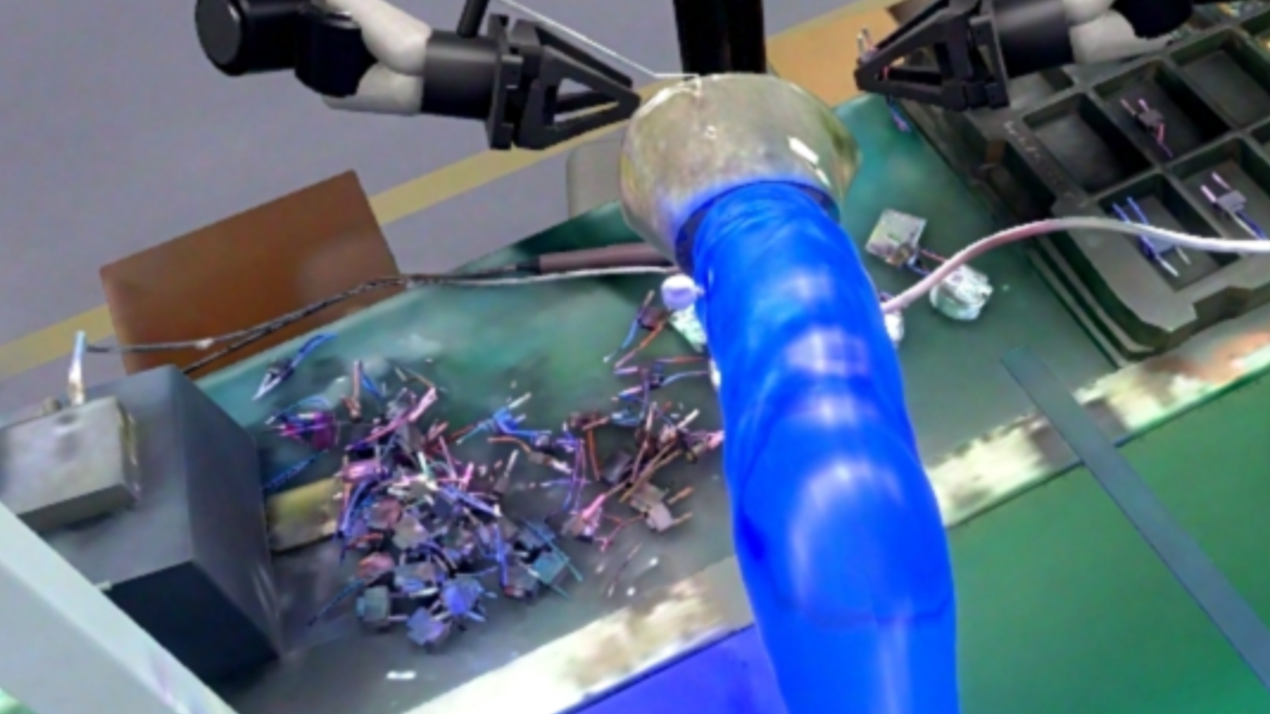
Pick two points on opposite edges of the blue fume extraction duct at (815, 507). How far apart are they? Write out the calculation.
Actual size ≈ 9.8 cm
Edge pixels: (732, 526), (929, 482)
Size in pixels = √((929 − 732)² + (526 − 482)²) = 202 px
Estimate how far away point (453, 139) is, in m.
2.169
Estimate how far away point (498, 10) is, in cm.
234.1
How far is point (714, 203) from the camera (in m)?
0.753
